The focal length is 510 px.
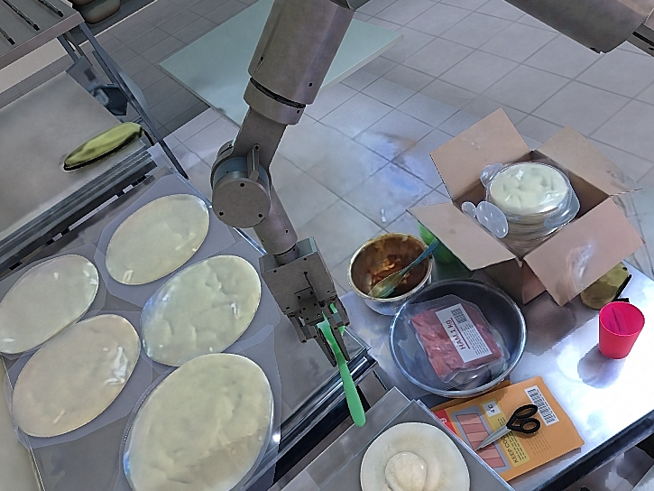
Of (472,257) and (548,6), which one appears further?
(472,257)

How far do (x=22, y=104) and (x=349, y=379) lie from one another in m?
1.929

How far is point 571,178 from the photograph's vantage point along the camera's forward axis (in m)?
1.072

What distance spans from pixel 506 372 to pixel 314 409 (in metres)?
0.359

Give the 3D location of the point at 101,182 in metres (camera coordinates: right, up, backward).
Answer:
(-0.657, 0.181, -1.534)

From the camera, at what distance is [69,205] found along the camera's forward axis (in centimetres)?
150.5

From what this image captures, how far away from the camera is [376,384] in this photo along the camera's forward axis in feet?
5.518

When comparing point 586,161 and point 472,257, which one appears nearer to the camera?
point 472,257

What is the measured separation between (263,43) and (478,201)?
2.580 feet

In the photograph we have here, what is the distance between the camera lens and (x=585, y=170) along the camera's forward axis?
105.6 centimetres

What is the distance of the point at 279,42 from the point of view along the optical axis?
47.6cm

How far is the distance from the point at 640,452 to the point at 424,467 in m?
0.973

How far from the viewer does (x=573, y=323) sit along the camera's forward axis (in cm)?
102.9

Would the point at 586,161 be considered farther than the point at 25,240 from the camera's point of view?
No

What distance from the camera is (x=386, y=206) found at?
7.306ft

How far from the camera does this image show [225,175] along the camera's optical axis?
0.526m

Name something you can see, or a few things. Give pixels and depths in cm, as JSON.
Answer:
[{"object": "large dough round", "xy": [182, 328], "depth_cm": 109.0}, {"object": "brown cardboard box", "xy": [595, 179], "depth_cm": 103.5}]

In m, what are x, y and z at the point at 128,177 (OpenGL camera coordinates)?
(-0.580, 0.197, -1.539)
